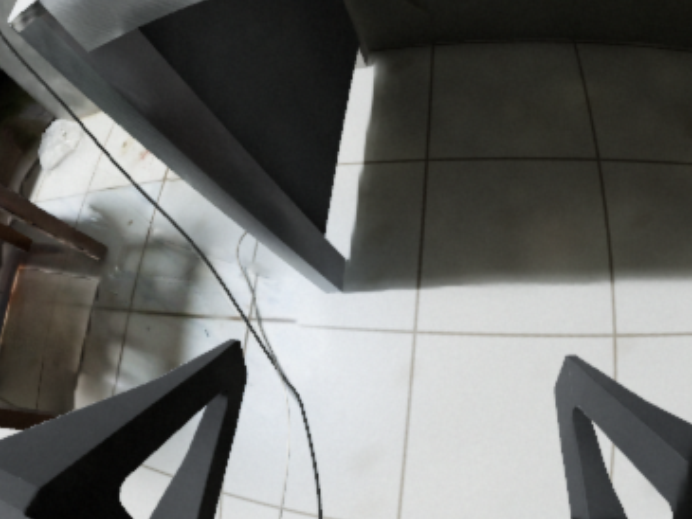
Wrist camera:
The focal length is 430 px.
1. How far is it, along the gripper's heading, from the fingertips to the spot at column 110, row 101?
0.192 m
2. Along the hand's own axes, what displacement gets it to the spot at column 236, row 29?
left by 0.188 m, up by 0.108 m and forward by 0.378 m
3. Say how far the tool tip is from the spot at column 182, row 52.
0.357 m
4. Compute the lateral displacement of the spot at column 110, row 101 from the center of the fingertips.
left by 0.223 m
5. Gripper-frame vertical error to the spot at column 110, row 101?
up by 0.060 m
